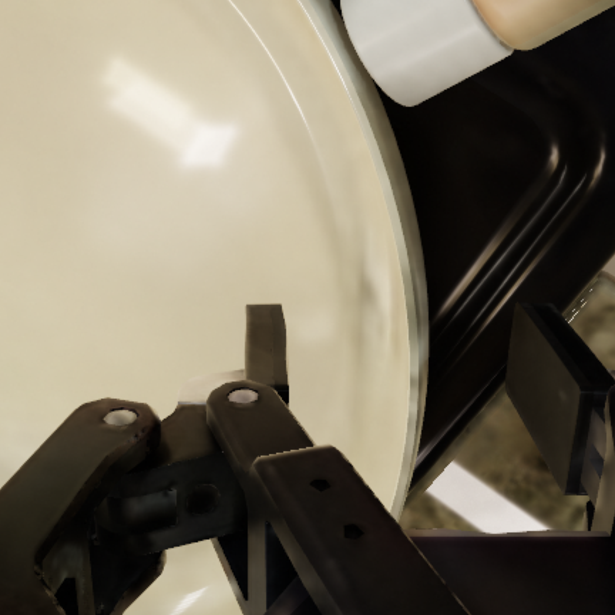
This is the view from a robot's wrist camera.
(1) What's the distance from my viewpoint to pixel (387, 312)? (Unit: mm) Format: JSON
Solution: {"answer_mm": 207}
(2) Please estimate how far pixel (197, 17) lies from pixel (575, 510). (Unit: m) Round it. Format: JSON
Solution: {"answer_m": 0.22}
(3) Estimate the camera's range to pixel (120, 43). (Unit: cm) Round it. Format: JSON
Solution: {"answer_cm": 21}
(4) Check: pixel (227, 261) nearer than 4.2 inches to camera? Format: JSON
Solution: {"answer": false}
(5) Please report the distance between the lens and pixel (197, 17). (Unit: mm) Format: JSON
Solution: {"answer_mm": 202}
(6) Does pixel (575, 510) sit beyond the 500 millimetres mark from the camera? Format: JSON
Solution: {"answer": false}
